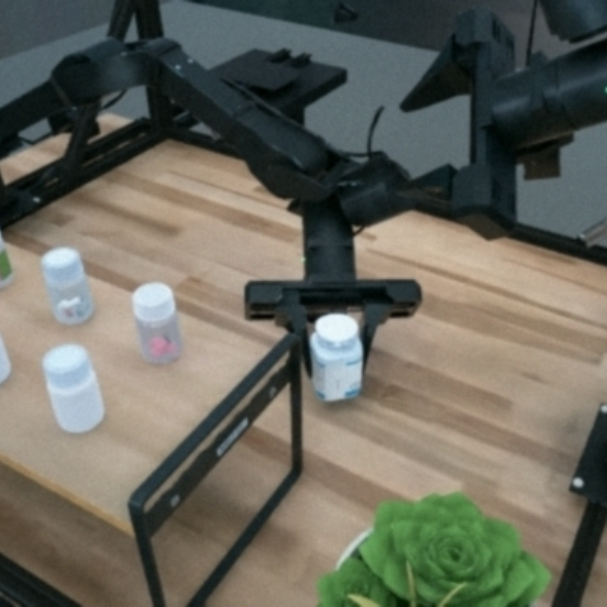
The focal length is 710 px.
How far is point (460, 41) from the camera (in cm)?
57.8
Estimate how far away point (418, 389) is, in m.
0.786
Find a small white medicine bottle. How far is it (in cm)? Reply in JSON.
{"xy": [85, 401], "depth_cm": 51.6}
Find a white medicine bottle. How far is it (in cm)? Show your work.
Location: (331, 378)
Opposite edges: (312, 366), (361, 366)
Size in pixels = 361 - 312 = 49 px
Real size: about 4.8 cm
Distance from the camera = focal length * real size / size in pixels = 710 * 4.8 / 49 = 69.6 cm
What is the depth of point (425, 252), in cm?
100.3
